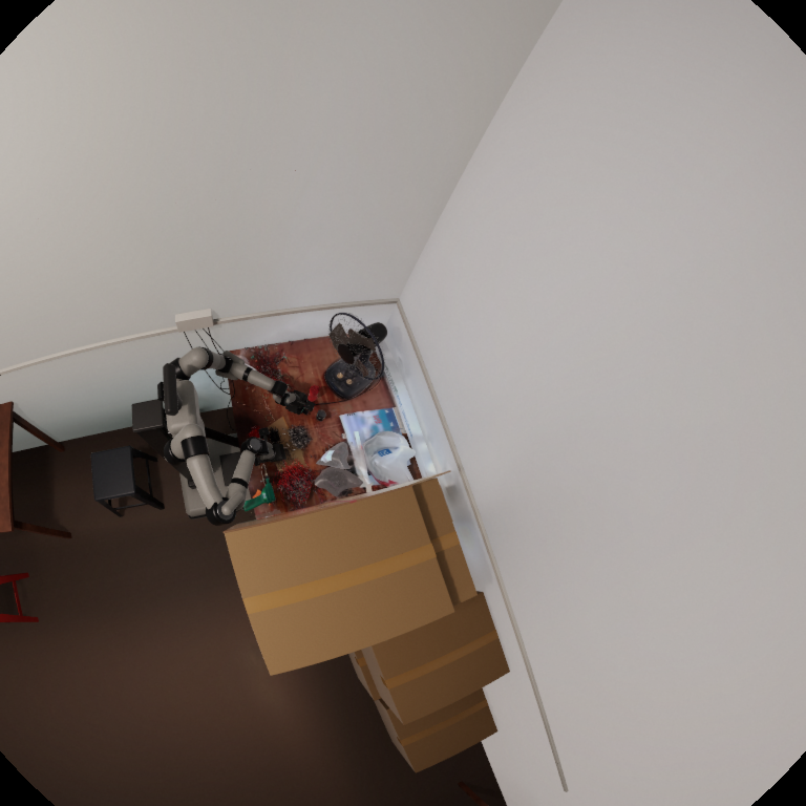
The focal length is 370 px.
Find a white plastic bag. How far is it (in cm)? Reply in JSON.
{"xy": [394, 447], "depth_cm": 175.4}
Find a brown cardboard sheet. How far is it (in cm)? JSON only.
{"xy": [295, 454], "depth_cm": 170.1}
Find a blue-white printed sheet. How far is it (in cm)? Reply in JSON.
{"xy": [372, 422], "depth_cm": 189.3}
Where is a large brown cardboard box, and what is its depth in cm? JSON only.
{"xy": [310, 579], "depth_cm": 104.2}
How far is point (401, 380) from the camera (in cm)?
196.4
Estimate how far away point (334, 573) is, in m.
1.074
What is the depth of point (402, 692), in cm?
127.1
